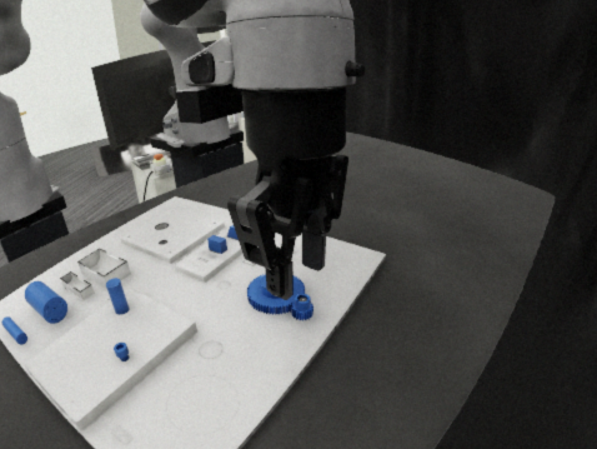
Camera-to-large blue cylinder @ (41,293) range?
Options: 343 millimetres | 184 millimetres | 99 millimetres
Answer:
343 millimetres
Find the distance between pixel (432,292) and the camera.
Options: 598 millimetres | 293 millimetres | 418 millimetres | 205 millimetres
Answer:
418 millimetres
How far would I have to move to get from the large blue cylinder @ (41,293) to pixel (364,285) in a straight line?
Options: 747 millimetres | 369 millimetres
Answer:
369 millimetres
Between pixel (364,285) and pixel (518,189), what's closest to the camera?
Options: pixel (518,189) | pixel (364,285)
Answer:
pixel (364,285)
Please report the distance between the lens and pixel (120,80).
Options: 1304 millimetres | 635 millimetres | 2674 millimetres
Answer:
1304 millimetres
Pixel (28,268) further away than pixel (229,178)?
Options: Yes | No
Answer:
No
